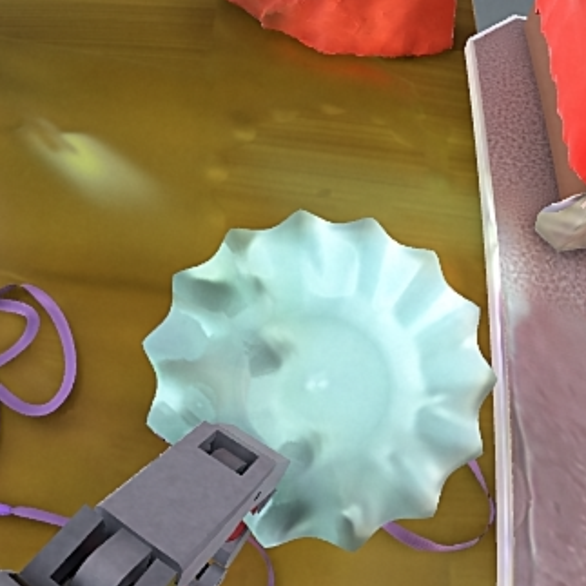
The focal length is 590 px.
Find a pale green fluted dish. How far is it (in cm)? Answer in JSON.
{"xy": [327, 383], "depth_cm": 33.5}
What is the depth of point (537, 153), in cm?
54.2
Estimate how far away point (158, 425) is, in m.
0.278
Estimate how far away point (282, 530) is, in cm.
26.6
